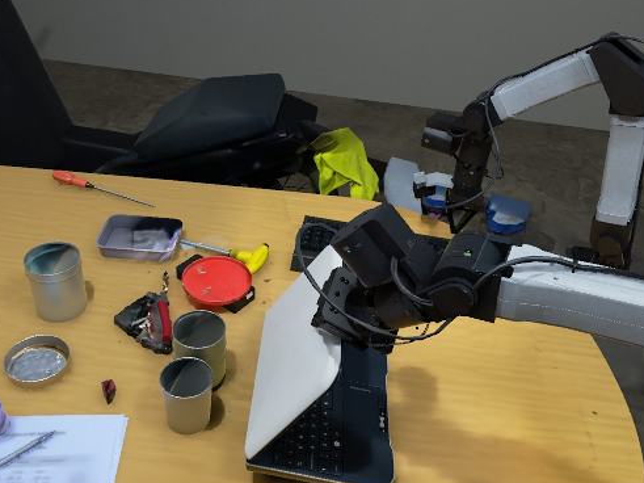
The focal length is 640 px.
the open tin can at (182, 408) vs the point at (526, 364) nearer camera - the open tin can at (182, 408)
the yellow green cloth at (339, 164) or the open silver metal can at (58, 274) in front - the open silver metal can
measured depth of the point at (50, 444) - 847 mm
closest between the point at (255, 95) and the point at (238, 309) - the point at (238, 309)
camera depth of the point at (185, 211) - 1299 mm
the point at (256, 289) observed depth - 1136 mm
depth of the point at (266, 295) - 1125 mm
